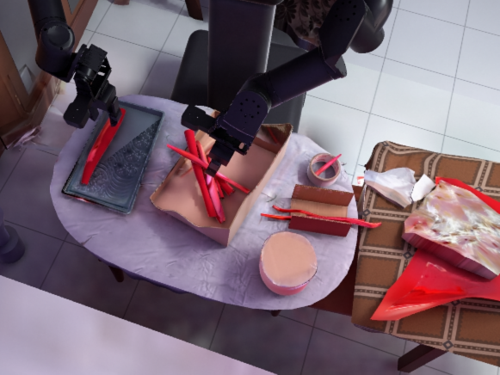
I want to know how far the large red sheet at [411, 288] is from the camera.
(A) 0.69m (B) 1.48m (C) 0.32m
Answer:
(B)
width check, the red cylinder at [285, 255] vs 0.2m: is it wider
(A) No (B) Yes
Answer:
(A)
